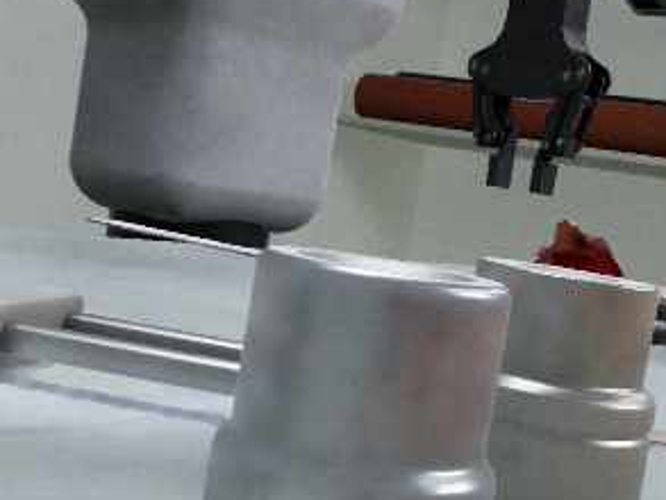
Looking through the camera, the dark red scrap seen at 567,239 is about 75.9 centimeters away.
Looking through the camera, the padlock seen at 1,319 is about 28.0 centimeters away.
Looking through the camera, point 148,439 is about 24.3 centimeters away.
